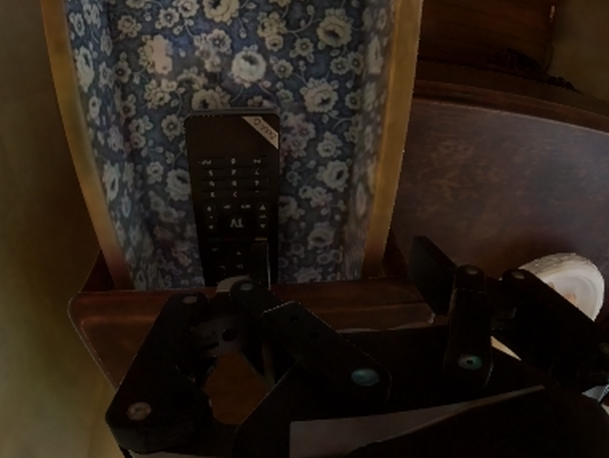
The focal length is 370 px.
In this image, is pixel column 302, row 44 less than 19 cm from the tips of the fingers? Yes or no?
Yes.
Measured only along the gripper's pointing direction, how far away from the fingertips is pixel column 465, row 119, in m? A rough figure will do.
About 0.12 m.
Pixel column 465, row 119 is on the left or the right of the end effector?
Right.
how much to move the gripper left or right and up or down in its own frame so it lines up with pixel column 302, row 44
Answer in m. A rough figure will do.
0.01 m left, 0.10 m up.
